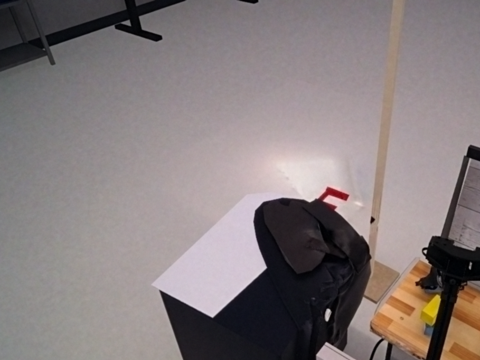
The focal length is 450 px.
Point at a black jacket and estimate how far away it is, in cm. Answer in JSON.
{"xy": [302, 260], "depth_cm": 118.3}
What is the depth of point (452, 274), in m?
0.67
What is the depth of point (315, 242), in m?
1.25
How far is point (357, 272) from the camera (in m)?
1.15
